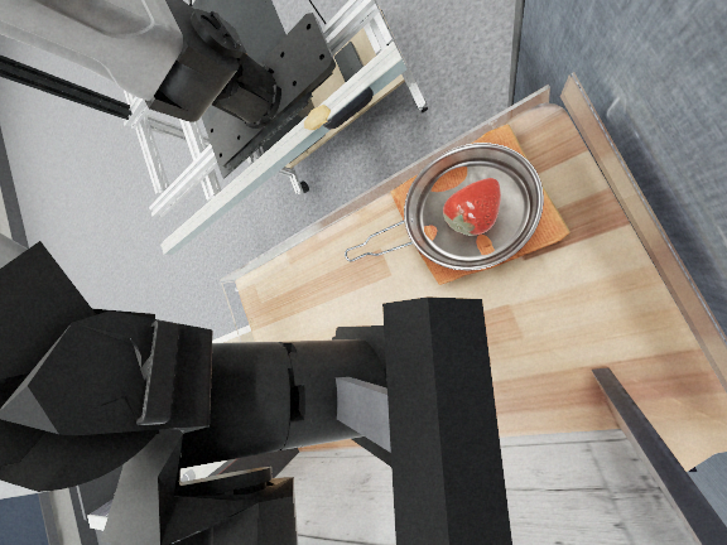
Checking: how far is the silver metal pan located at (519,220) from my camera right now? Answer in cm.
Looks like 26.0 centimetres.

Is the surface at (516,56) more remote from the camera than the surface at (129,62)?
yes

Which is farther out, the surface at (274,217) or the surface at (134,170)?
The surface at (134,170), by depth.

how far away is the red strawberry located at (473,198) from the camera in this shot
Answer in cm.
It's 23.4 centimetres away.

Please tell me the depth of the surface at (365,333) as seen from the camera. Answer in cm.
Approximately 18.7 centimetres.

